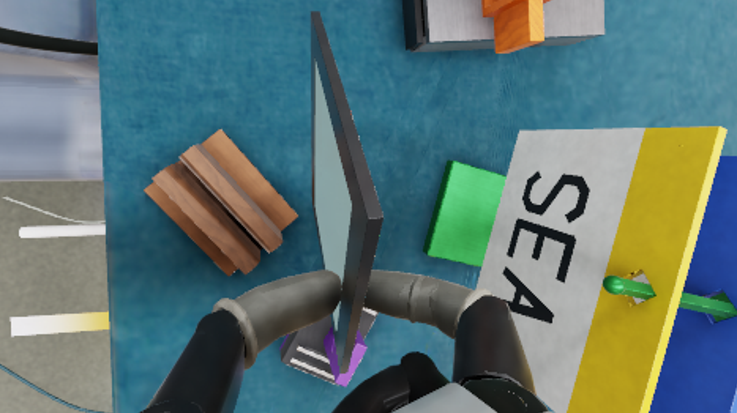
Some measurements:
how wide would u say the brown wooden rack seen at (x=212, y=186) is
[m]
0.093 m

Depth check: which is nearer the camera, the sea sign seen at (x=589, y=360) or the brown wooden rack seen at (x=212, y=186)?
The sea sign

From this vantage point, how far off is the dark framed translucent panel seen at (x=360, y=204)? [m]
0.094 m

